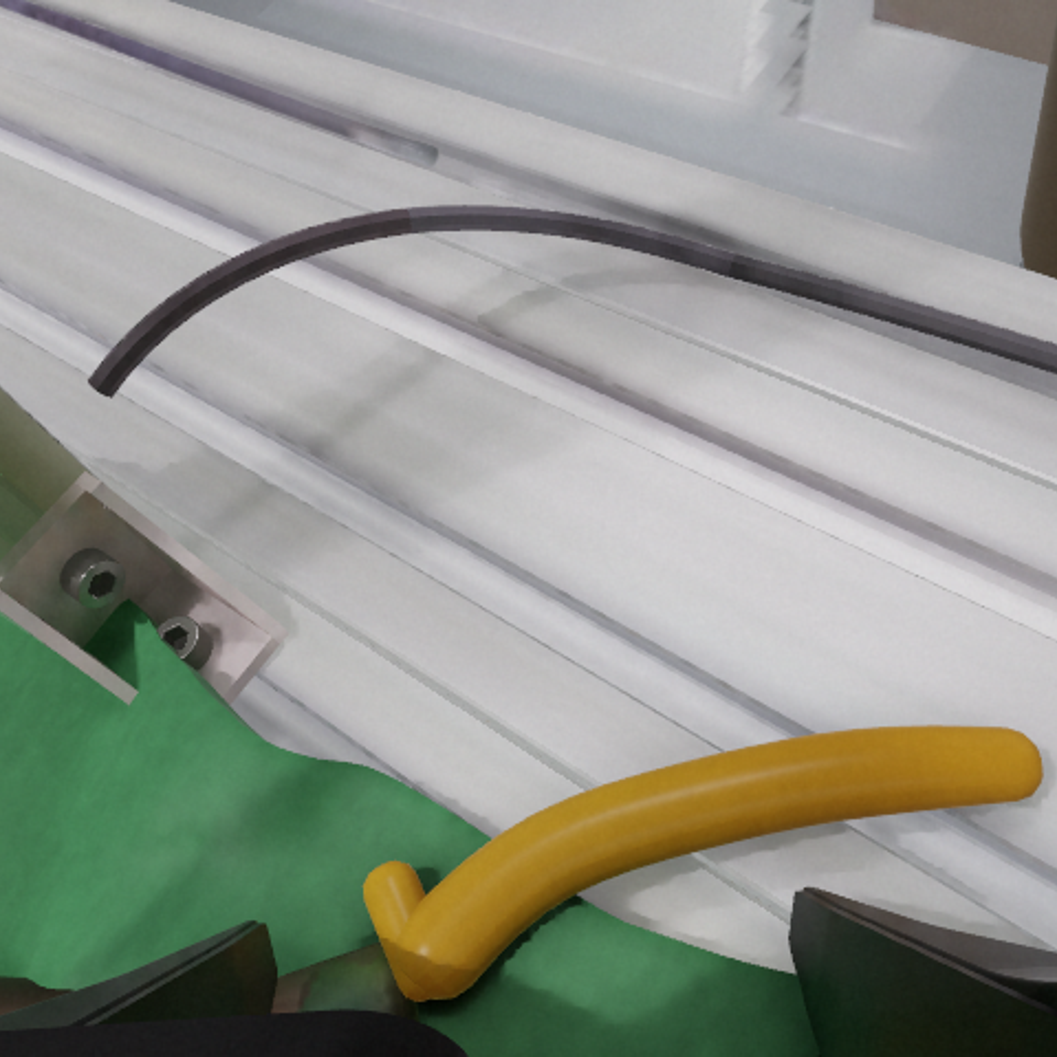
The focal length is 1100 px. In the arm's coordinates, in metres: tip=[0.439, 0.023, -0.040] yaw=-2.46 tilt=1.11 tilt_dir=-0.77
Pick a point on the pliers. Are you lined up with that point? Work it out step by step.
Pliers: at (681, 811)
Spot straight below the gripper: (547, 939)
Offset right in the picture: about 0.022 m
Offset up in the picture: about 0.016 m
Picture right, in the arm's axes = (cos(yaw), sin(yaw)) = (cos(-2.46), sin(-2.46)) = (-0.777, -0.630)
Picture up, in the arm's axes = (-sin(yaw), cos(yaw)) = (0.630, -0.777)
Move = offset right * picture right + offset up * picture up = 0.022 * (-0.777, -0.630) + 0.016 * (0.630, -0.777) = (-0.007, -0.026) m
Target = tip + move = (0.439, 0.023) + (-0.007, -0.026) = (0.432, -0.003) m
Length of the move = sqrt((-0.007)^2 + (-0.026)^2) = 0.027 m
Lined up (within 0.02 m)? 0.027 >= 0.02, so no
